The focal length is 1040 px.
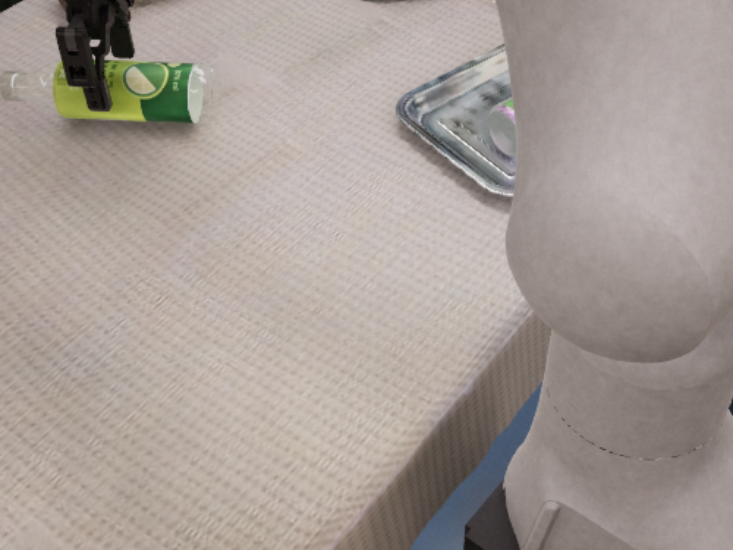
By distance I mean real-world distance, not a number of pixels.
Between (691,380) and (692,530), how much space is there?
12.3 centimetres

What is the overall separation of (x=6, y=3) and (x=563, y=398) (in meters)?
1.281

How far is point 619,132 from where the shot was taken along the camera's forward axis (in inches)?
15.82

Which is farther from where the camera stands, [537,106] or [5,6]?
[5,6]

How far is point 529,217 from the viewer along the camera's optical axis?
0.423 metres

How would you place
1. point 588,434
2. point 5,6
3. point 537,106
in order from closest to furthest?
point 537,106 → point 588,434 → point 5,6

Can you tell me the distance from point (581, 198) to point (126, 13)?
2.382 feet

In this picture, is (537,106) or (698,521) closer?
(537,106)

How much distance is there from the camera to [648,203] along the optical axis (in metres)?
0.393

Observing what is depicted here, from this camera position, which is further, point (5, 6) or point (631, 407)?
point (5, 6)

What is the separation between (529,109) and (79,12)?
0.608m

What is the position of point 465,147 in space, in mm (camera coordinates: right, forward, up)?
(96, 1004, 124)

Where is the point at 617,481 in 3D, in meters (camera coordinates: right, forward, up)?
(0.148, 0.612, -0.121)

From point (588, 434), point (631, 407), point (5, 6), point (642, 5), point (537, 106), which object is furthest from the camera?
point (5, 6)

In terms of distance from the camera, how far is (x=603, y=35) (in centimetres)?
40.3

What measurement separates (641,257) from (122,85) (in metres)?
0.719

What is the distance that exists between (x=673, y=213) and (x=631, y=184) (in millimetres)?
19

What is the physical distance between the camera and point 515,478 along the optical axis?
0.719 meters

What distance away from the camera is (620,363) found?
546 mm

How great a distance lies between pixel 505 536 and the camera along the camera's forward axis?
2.340 feet

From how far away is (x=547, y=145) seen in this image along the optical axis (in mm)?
422

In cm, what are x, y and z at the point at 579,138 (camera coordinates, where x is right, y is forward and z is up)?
(8.5, 41.0, 5.4)

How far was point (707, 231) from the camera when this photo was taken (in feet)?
1.301
